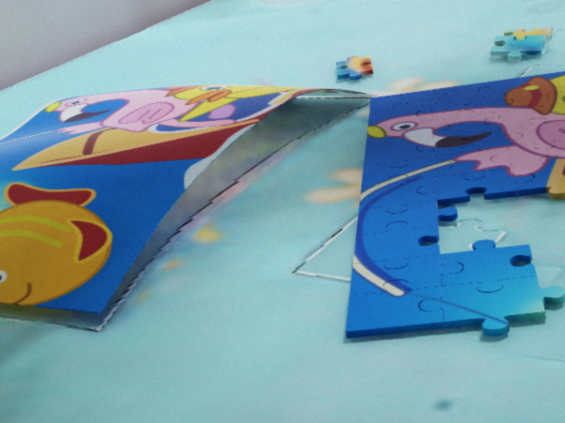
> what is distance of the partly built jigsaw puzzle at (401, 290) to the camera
About 23.1 centimetres.
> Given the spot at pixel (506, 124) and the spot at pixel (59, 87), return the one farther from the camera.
Farther: the spot at pixel (59, 87)
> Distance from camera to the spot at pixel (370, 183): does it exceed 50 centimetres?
No
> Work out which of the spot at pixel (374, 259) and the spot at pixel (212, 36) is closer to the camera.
The spot at pixel (374, 259) is the nearer one.
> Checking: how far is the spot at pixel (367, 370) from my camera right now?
It's 21.0 centimetres away.
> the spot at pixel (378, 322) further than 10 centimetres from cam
Yes
